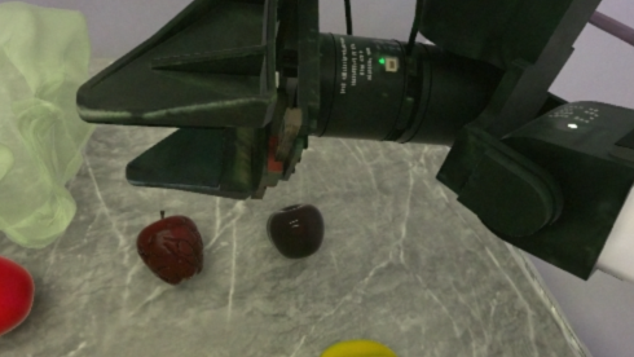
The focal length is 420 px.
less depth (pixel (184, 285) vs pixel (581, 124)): Pixel (581, 124)
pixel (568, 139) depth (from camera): 8 inches
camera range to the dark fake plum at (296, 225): 18 inches
